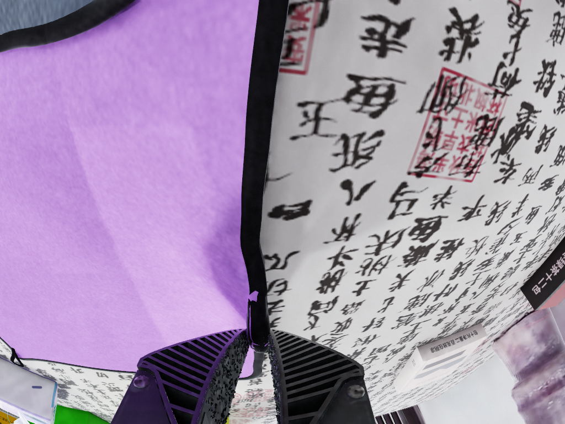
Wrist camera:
(1) what depth is the small white box at column 463, row 344 at
[meters] A rough figure will do.
Solution: Maybe 0.26 m.
(2) Compute the depth of pixel column 63, row 392 in camera coordinates. [meters] A rough figure will do.
Solution: 0.28 m.
(3) I'm wondering how far the small white box at column 463, row 344 is from pixel column 314, row 116. [meters] A rough figure will do.
Solution: I'd say 0.31 m.
(4) For this photo, is pixel column 24, row 102 or pixel column 525, row 347 closer to the camera?
Solution: Pretty sure it's pixel column 24, row 102.
